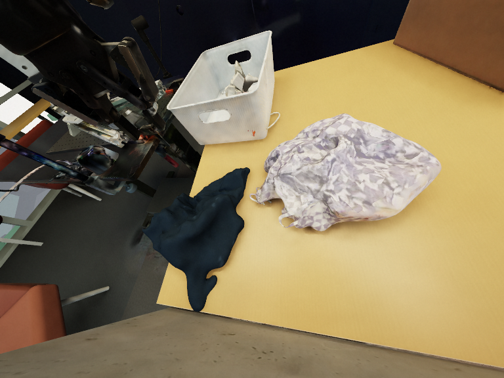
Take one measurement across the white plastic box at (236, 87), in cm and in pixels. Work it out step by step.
Real span: about 34.7 cm
Edge pixels: (175, 93), (274, 84)
Span in the image = sqrt((274 - 175)^2 + (93 - 84)^2) = 99 px
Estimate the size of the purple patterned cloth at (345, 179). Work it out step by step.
Real span: about 21.6 cm
Edge pixels: (323, 230), (371, 123)
Span in the image = sqrt((371 - 323)^2 + (230 - 123)^2) = 117 px
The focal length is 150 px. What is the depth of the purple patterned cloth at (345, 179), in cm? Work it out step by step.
Distance from the camera = focal length * real span / span in the image = 150 * 21.6 / 117 = 27.7 cm
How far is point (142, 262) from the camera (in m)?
1.230
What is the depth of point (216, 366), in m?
0.152
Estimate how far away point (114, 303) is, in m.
1.125
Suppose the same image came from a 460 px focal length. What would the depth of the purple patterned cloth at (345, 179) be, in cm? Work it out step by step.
Distance from the camera = focal length * real span / span in the image = 460 * 21.6 / 117 = 84.9 cm
